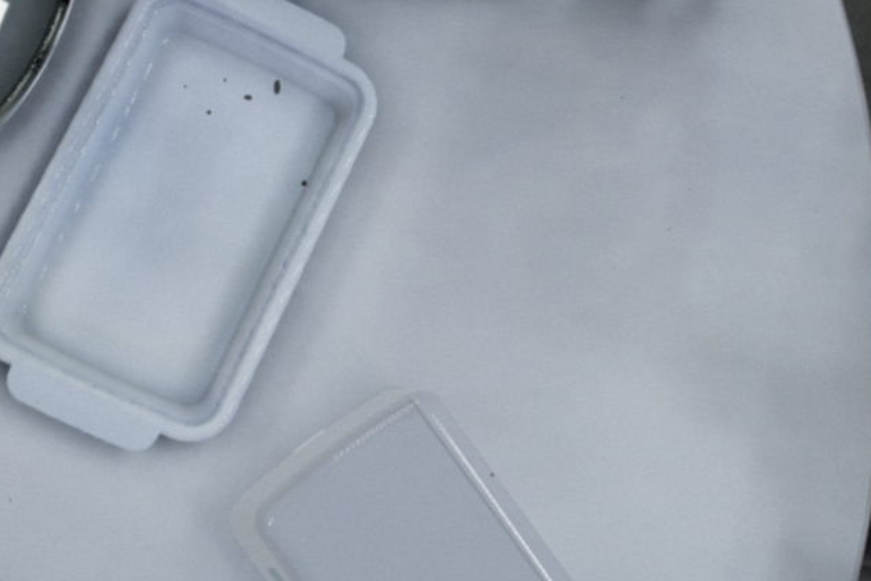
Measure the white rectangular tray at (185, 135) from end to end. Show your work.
Physical span ≈ 17.9 cm
Opposite edges: (71, 425), (284, 0)
Apparent span = √((284 - 71)² + (425 - 0)²) = 475 px
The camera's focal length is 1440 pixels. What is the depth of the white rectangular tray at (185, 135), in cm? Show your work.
Depth = focal length × physical span / apparent span = 1440 × 17.9 / 475 = 54.3 cm
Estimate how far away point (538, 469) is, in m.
0.563
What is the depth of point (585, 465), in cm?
56.7
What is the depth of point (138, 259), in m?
0.546
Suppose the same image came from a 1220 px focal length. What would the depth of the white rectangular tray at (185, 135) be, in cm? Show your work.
Depth = focal length × physical span / apparent span = 1220 × 17.9 / 475 = 46.0 cm
